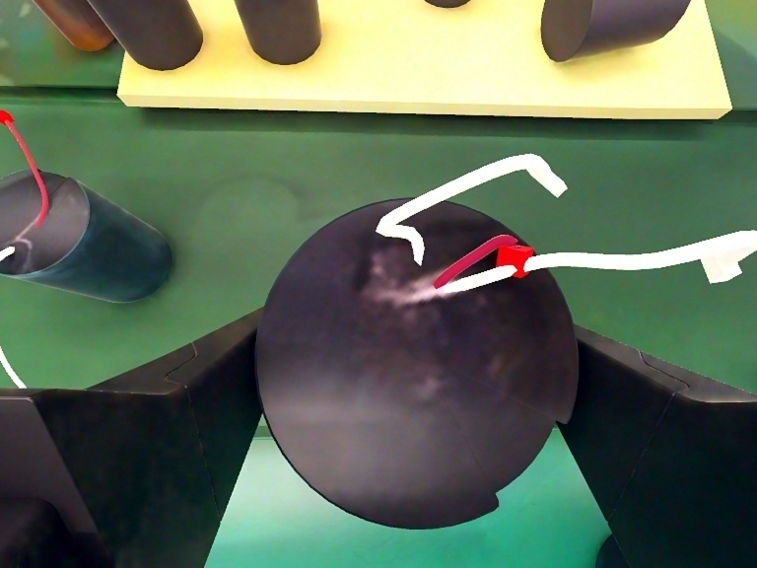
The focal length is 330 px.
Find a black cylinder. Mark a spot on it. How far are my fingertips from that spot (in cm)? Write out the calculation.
Where the fingertips would meet: pixel (398, 319), depth ≈ 11.0 cm
Black cylinder: pixel (433, 396), depth ≈ 7.5 cm
Ahead = object depth - fingertip depth = 7.5 - 11.0 = -3.5 cm
Right of the fingertips ≈ 0.6 cm
Down from the fingertips ≈ 1.4 cm
Total distance = sqrt(ahead^2 + right^2 + down^2) = sqrt((-3.5)^2 + 0.6^2 + 1.4^2) = 3.8 cm
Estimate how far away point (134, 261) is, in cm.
26.5
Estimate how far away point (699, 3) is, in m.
0.370
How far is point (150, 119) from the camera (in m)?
0.349
